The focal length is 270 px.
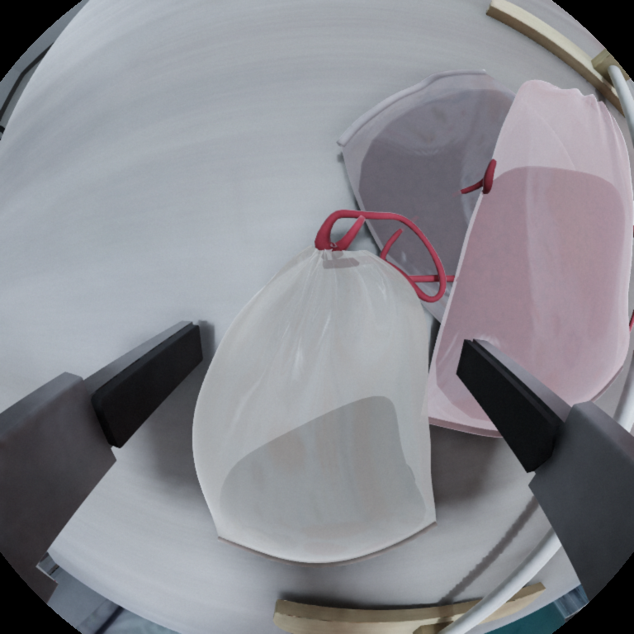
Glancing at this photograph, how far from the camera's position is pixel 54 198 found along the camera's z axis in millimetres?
96

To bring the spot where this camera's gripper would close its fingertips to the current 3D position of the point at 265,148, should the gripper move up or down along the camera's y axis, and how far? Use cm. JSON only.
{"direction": "up", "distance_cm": 7.5}

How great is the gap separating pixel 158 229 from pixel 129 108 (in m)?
0.086

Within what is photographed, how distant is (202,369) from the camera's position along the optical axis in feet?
0.308

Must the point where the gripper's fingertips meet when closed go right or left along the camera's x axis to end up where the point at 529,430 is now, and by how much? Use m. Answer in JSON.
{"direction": "right", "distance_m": 0.039}

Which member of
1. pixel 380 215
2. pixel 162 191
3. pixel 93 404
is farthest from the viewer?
pixel 162 191

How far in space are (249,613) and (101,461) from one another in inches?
7.47

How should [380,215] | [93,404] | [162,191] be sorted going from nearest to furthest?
[93,404] < [380,215] < [162,191]

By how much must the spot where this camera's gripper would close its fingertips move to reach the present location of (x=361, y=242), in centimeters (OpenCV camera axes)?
(1.1, -3.6, 0.9)

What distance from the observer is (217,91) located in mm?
88

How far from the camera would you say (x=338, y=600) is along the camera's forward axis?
0.098 metres

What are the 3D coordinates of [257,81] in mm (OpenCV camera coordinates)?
(-26, -105, 87)

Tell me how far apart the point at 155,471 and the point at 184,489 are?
17 mm

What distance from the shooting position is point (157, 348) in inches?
2.38

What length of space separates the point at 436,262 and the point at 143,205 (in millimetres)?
114

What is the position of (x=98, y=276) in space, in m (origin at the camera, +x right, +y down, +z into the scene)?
(-0.100, -0.018, 0.095)

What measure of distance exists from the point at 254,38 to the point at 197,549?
0.276 metres

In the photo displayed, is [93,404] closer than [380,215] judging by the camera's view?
Yes

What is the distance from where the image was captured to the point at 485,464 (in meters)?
0.090

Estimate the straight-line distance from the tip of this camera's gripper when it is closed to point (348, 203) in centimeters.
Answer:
5.1

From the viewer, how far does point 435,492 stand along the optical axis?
0.300 feet

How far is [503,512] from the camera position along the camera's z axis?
9.0cm

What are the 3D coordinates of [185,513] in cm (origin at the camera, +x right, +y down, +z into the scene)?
(-6.5, 9.7, 9.9)

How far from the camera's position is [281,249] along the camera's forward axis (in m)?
0.090

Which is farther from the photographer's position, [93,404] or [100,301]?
[100,301]

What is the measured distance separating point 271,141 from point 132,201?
0.066 m

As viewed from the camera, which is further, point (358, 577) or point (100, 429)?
point (358, 577)
